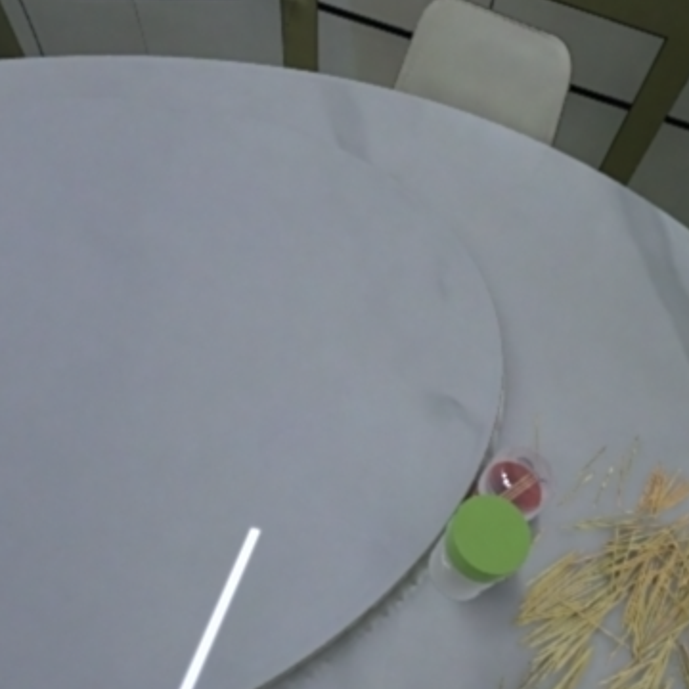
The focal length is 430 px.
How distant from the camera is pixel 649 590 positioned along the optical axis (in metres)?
0.268

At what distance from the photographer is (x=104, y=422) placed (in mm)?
345

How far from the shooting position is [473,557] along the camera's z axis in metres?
0.218

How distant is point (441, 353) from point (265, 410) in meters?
0.166

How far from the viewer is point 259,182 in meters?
0.577

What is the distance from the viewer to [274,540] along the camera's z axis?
280 mm

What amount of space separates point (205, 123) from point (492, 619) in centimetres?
66.1

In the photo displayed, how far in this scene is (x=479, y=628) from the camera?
0.258 m

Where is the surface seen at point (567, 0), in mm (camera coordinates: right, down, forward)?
(710, -967, 1356)

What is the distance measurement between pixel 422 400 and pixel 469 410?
0.140 feet

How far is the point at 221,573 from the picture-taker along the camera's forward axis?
26.7 cm

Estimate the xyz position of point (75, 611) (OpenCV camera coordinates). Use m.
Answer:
(-0.141, 0.158, 0.256)

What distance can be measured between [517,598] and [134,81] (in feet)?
2.797

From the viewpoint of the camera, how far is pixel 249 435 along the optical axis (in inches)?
13.27

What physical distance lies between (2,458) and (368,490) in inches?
9.26

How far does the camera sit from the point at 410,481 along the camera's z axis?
12.15 inches

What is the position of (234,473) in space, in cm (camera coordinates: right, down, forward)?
(-6.6, 10.2, 31.5)
